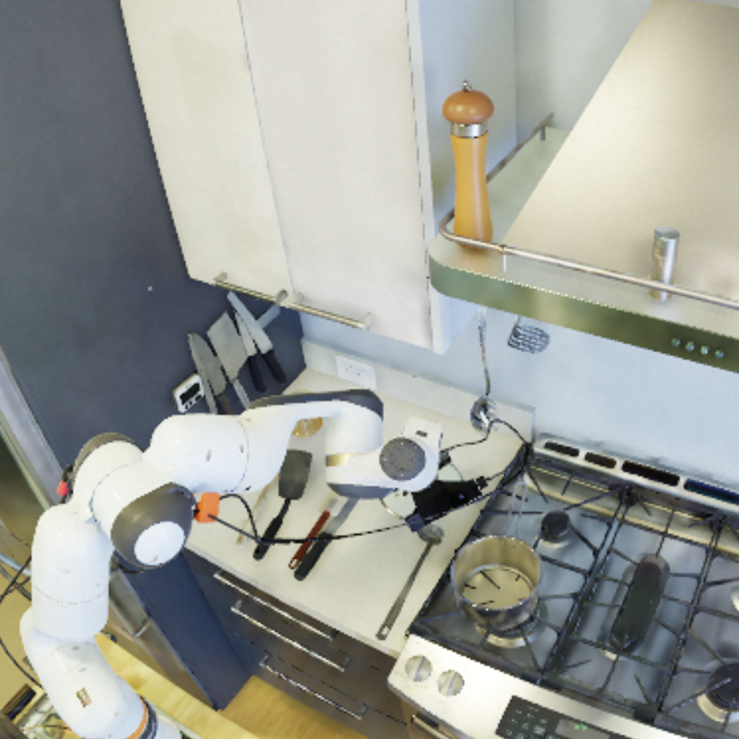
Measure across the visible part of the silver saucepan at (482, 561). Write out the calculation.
Real size ≈ 16.5 cm
Edge pixels: (450, 568), (536, 551)
Size in pixels = sqrt((536 - 450)^2 + (568 - 551)^2) = 88 px
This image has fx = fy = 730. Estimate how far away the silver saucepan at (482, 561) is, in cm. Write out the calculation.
Depth = focal length * real size / size in pixels = 730 * 16.5 / 88 = 136.9 cm
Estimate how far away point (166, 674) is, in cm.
177.2
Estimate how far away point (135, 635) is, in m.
1.64
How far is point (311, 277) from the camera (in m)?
1.34
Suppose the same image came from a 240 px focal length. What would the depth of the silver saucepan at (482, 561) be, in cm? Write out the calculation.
Depth = focal length * real size / size in pixels = 240 * 16.5 / 88 = 45.0 cm
